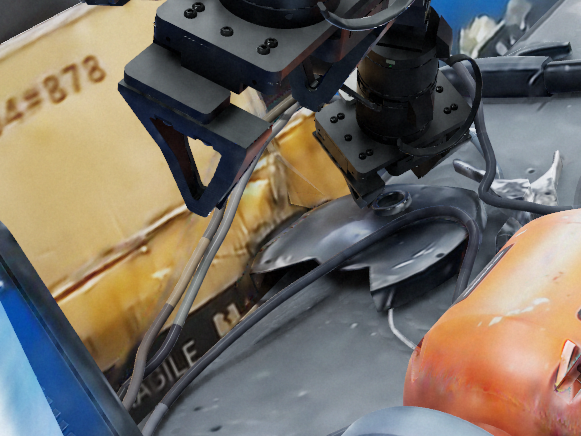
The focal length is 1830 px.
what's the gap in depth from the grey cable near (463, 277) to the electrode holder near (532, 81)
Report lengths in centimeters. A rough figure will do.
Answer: 26
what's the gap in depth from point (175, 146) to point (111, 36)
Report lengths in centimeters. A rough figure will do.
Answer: 55
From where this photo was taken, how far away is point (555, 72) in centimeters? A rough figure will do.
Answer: 155
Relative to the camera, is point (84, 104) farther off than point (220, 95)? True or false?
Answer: True.
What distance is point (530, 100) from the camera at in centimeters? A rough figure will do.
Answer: 157
